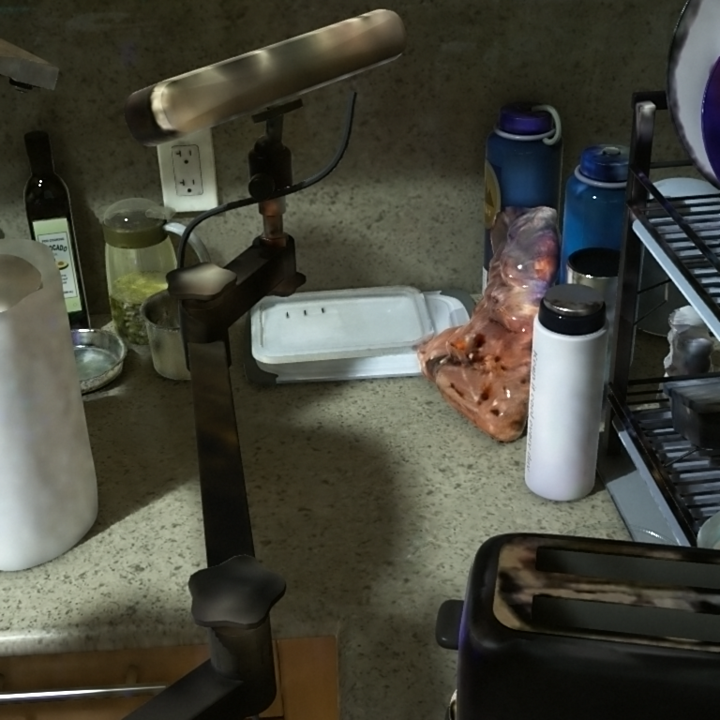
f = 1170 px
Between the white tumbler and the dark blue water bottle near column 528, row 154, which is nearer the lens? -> The white tumbler is nearer the lens.
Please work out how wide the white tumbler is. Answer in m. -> About 0.07 m across.
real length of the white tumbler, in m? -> I make the white tumbler about 0.23 m.
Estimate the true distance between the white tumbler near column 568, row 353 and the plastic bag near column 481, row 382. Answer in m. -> Close to 0.22 m.
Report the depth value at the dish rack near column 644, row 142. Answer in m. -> The dish rack near column 644, row 142 sits about 1.08 m away.
